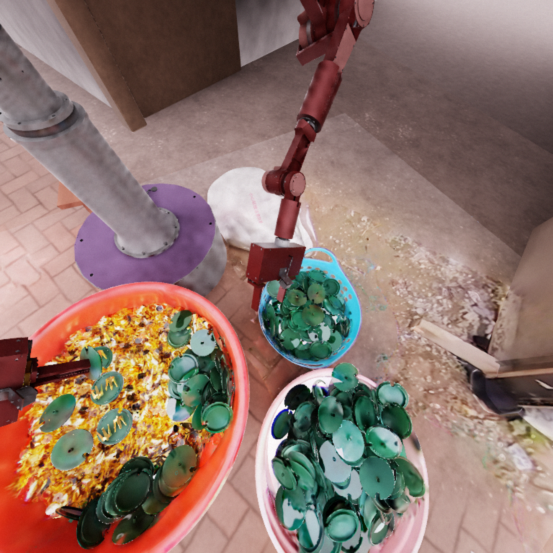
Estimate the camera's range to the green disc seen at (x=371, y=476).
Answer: 441 millimetres.
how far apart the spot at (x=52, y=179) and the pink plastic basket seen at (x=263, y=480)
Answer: Around 2058 millimetres, point to point.
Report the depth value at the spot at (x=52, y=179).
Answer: The depth is 1317 millimetres.
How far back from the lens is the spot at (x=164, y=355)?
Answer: That's 573 millimetres.
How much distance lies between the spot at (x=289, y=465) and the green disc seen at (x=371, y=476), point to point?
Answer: Estimated: 187 millimetres.
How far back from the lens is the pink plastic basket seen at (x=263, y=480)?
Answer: The depth is 479 millimetres.
